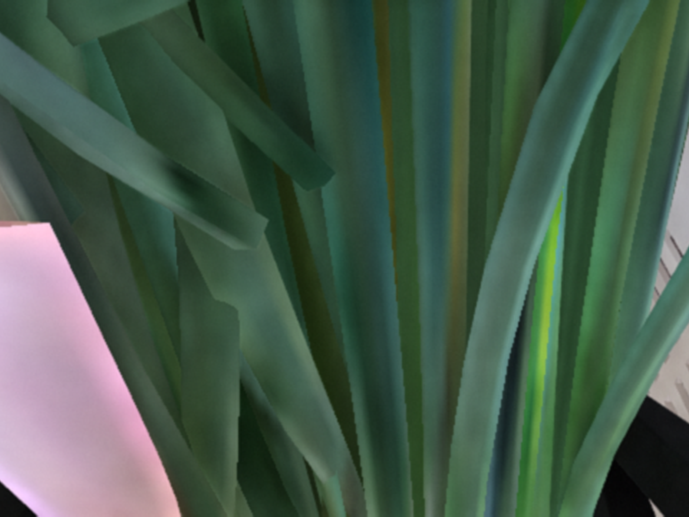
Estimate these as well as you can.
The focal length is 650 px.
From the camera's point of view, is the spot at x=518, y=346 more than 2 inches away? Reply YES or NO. YES.
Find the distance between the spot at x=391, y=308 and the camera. 2.7 inches.
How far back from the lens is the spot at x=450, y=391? 3.0 inches.
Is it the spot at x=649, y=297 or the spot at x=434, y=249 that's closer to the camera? The spot at x=434, y=249.
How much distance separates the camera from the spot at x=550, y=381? 3.3 inches.
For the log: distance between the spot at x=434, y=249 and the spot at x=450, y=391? 0.8 inches.
